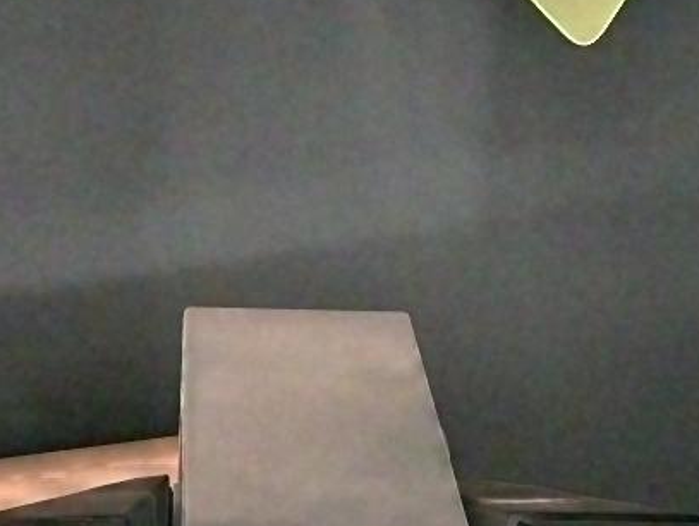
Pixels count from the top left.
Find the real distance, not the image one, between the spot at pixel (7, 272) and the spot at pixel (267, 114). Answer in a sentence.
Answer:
Measured in 3D, the distance from the spot at pixel (7, 272) to the spot at pixel (267, 114) is 4.5cm.
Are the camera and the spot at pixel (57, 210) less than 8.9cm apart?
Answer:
no
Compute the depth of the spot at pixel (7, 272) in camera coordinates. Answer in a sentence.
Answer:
From the lens, the spot at pixel (7, 272) is about 21.0cm away.
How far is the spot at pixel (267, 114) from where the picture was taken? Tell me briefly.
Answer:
The scene depth at the spot at pixel (267, 114) is 20.1cm.
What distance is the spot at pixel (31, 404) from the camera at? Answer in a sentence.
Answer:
The spot at pixel (31, 404) appears at a camera distance of 22.1cm.
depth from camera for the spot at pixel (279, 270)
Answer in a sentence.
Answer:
The distance from the camera to the spot at pixel (279, 270) is 21.3cm.
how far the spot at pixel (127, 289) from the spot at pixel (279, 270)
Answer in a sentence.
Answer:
The straight-line distance between the spot at pixel (127, 289) and the spot at pixel (279, 270) is 2.2cm.
